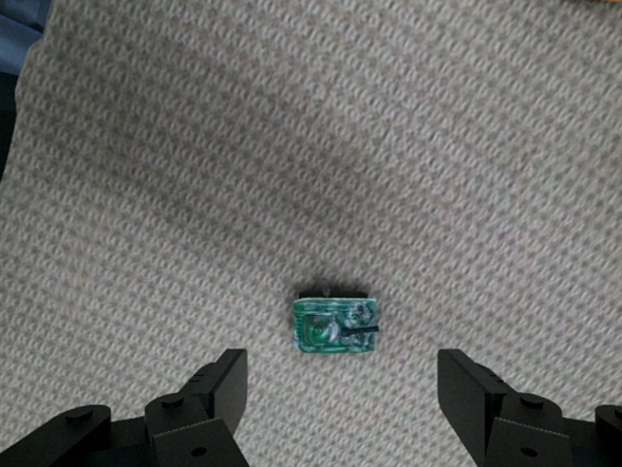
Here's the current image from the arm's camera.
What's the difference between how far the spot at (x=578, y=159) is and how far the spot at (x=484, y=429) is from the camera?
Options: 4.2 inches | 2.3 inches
4.2 inches
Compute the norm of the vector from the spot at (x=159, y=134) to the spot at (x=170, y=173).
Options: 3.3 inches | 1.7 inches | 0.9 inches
0.9 inches
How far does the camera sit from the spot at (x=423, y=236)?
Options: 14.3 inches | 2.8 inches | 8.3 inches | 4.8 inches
8.3 inches
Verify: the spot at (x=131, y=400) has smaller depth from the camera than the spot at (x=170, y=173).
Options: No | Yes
No
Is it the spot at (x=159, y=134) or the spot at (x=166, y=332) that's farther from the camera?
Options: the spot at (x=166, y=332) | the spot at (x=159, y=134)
the spot at (x=166, y=332)
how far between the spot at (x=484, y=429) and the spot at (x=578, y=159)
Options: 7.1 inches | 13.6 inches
7.1 inches
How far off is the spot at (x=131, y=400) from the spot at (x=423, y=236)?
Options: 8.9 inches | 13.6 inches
8.9 inches
